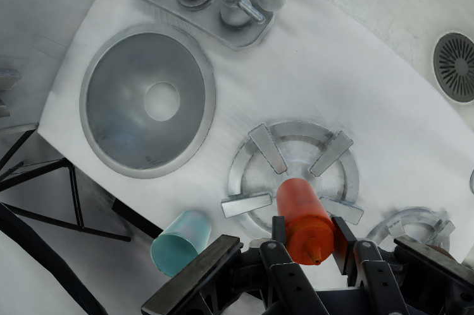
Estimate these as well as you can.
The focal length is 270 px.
- vertical offset of the faucet handle at x=232, y=10 from the tool axis in the tool frame? A rough figure will do. Tell me briefly.
- The faucet handle at x=232, y=10 is 16 cm up.
- In the direction the gripper is pointing, how far off is the faucet handle at x=232, y=10? A rough figure will do. Tell me briefly.
- Approximately 5 cm.
- How far above or below the gripper's pointing line is the grey sink bowl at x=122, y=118 in the wrist camera image? A rough figure will do. Tell me briefly.
- Move 7 cm up.
